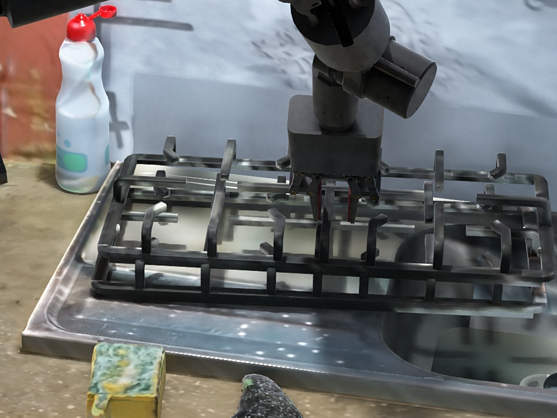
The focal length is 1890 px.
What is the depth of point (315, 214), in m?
2.102
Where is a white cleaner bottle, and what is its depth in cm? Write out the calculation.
Pixel: (91, 148)
Endpoints: (56, 115), (109, 115)
Apparent size = 109 − 56 = 53 px
Actual size ≈ 6.4 cm
Distance = focal length × actual size / apparent size = 1890 × 6.4 / 53 = 228.2 cm
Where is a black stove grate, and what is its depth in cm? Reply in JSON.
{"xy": [170, 155], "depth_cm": 219.9}
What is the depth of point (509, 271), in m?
2.033
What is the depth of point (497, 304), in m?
2.048
